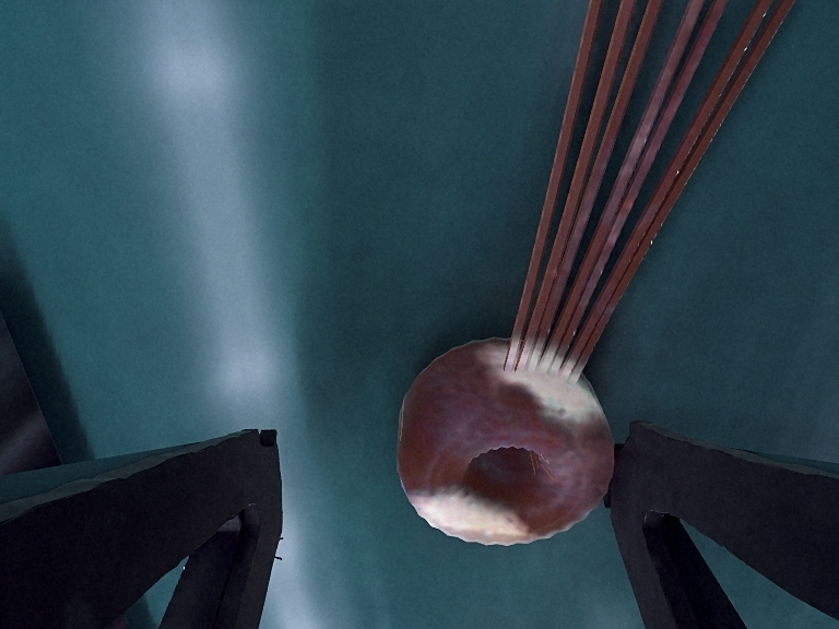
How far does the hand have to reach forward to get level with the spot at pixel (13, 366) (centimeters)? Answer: About 0.9cm.
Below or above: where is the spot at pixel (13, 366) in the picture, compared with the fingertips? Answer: Above.
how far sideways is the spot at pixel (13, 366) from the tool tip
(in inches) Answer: Left 2.8in.
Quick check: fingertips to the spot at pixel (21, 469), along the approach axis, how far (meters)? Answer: About 0.007m.
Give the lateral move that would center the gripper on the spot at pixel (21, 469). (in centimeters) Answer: Left 7.1cm.
